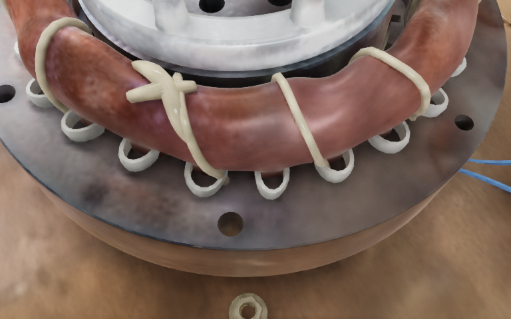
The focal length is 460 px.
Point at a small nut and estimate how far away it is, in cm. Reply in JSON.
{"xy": [236, 312], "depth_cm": 12.8}
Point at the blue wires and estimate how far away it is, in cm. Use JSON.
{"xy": [484, 161], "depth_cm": 15.2}
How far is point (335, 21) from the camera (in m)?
0.085
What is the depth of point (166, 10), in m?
0.080
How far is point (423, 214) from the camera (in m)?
0.144
